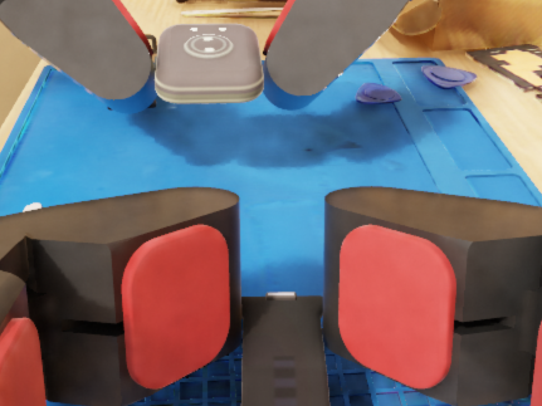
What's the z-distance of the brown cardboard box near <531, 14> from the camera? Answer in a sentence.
In this image, the depth of the brown cardboard box near <531, 14> is roughly 41.8 cm.
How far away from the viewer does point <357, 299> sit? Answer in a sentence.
From the viewpoint of this photo, point <357, 299> is 16.0 cm away.
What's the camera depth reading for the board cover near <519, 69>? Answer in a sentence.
Judging by eye, the board cover near <519, 69> is 39.3 cm from the camera.
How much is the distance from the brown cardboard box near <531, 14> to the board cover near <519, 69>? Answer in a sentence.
The 3D distance between the brown cardboard box near <531, 14> and the board cover near <519, 69> comes to 4.8 cm.
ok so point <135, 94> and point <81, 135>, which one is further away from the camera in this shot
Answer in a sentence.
Of point <135, 94> and point <81, 135>, the one farther from the camera is point <81, 135>.
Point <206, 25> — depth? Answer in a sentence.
Point <206, 25> is at a depth of 26.6 cm.
